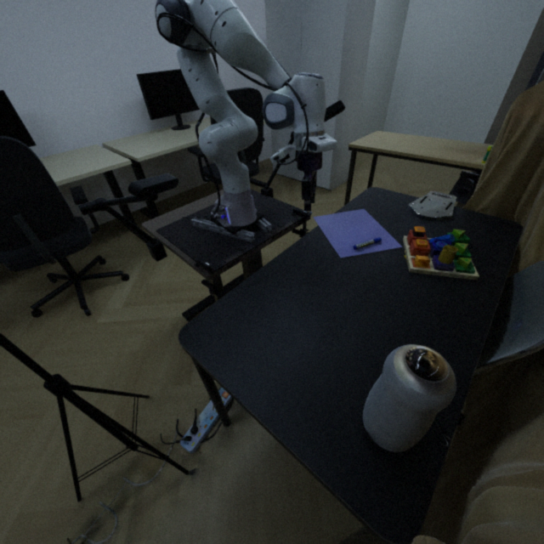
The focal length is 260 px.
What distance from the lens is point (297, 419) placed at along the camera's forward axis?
0.594 metres

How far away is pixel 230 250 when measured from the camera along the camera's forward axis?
1.073 meters

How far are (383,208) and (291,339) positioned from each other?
0.879m

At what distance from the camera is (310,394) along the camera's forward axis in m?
0.633

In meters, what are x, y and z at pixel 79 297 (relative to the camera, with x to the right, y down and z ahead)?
(-1.324, 0.178, 1.820)

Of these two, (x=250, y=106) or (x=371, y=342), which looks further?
(x=250, y=106)

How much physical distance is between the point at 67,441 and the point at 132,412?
1.521ft

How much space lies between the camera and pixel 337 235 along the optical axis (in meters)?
1.132

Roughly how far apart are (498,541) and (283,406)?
1.262 ft

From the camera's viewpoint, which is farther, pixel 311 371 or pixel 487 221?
pixel 487 221

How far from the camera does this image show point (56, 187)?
1411mm

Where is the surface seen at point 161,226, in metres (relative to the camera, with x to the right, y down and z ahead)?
(-0.530, -0.217, 1.264)

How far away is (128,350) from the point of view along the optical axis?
1.601m

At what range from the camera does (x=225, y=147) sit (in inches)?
35.47

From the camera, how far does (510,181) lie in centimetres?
109.3

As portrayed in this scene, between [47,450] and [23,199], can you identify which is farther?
[23,199]

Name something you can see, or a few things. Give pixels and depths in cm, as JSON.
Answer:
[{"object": "silver metal plate", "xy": [434, 204], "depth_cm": 125.3}, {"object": "lavender paper sheet", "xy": [361, 226], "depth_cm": 117.3}, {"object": "cream wooden puzzle board", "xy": [407, 256], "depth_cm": 98.2}]

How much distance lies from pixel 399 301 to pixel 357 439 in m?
0.443
